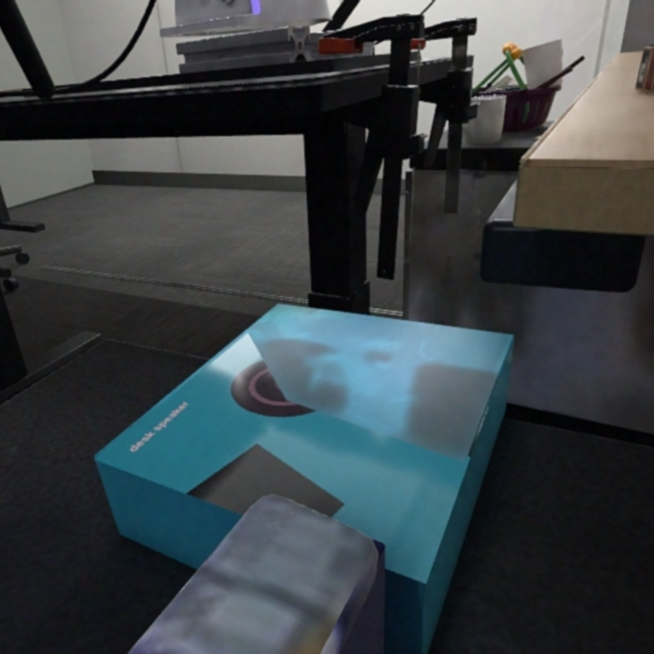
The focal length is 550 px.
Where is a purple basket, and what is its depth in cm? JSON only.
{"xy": [536, 94], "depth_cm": 107.7}
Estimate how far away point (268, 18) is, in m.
0.631
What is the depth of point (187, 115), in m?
0.472
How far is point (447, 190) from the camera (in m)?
0.819
